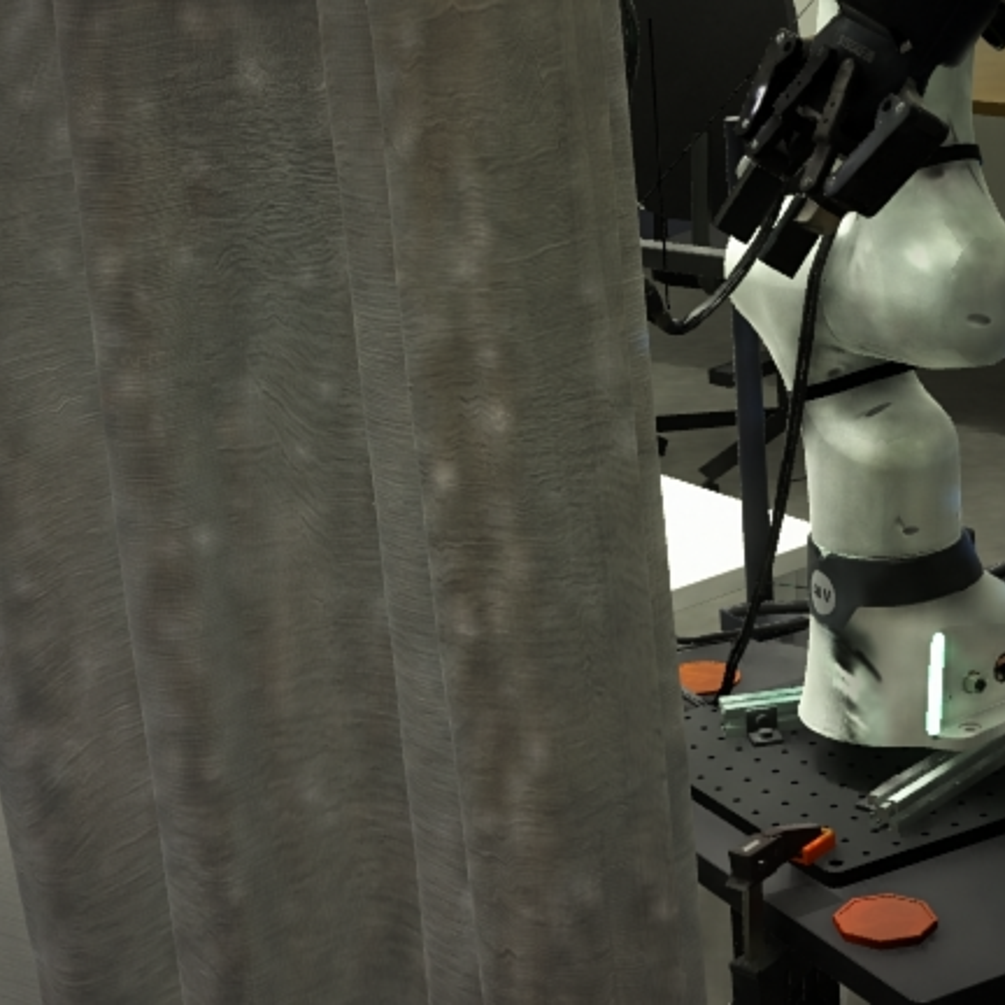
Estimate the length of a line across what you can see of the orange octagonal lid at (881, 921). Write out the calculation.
True span ≈ 6.6 cm
Edge pixels: (837, 928), (935, 914)
Span in pixels = √((935 − 837)² + (928 − 914)²) = 99 px
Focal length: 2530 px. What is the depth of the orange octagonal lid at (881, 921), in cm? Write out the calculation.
Depth = focal length × true span ÷ span in pixels = 2530 × 6.6 ÷ 99 = 168.7 cm
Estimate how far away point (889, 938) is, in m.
1.67
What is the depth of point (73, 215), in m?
1.56
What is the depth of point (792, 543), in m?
2.65
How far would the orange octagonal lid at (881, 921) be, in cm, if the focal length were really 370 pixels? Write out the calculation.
Depth = focal length × true span ÷ span in pixels = 370 × 6.6 ÷ 99 = 24.7 cm
